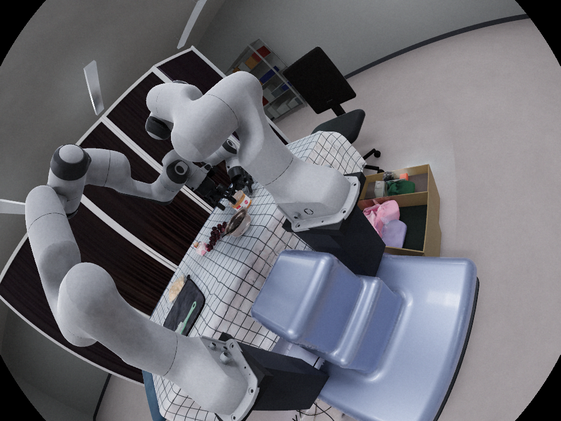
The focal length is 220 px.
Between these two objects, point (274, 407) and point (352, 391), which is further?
point (352, 391)

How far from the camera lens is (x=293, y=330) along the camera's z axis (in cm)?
36.8

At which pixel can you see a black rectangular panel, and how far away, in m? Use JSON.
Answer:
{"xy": [307, 76], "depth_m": 1.372}

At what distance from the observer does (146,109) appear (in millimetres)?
1237

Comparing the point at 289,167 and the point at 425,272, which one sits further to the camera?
the point at 425,272

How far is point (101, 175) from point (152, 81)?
1.245m

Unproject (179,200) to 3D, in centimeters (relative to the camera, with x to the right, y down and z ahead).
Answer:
(-71.3, -7.2, 142.8)

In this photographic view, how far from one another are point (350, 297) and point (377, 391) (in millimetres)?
327

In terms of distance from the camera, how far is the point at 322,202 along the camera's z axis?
0.460 m

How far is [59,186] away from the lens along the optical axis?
30.8cm

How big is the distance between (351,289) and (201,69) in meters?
1.941

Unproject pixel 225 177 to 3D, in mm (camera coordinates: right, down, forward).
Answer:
(-420, -255, 1626)

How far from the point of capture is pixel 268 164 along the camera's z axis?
0.464 m

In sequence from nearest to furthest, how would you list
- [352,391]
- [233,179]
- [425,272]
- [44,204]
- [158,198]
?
[44,204]
[352,391]
[425,272]
[158,198]
[233,179]

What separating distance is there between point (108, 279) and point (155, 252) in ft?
3.865

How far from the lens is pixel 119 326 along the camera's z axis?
0.251 m

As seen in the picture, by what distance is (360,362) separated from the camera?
41.4 centimetres

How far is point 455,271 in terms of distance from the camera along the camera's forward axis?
48.0 centimetres
